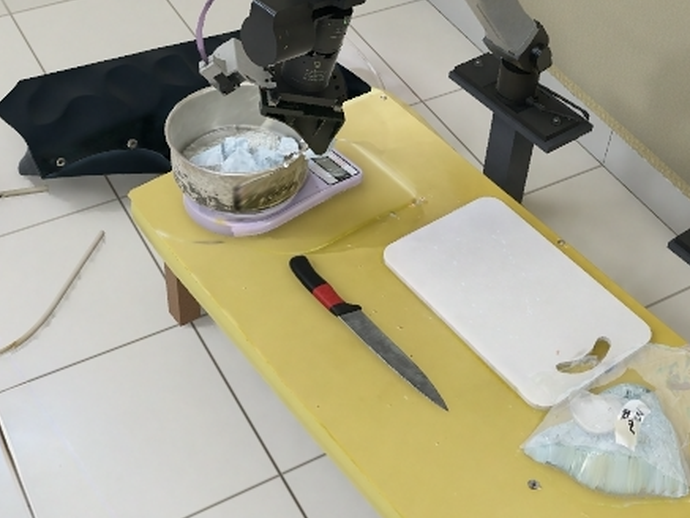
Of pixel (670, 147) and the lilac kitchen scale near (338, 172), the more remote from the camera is pixel (670, 147).
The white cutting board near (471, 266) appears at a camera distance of 1.41 m.
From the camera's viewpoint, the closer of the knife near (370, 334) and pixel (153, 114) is the knife near (370, 334).
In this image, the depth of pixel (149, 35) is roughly 2.14 m.
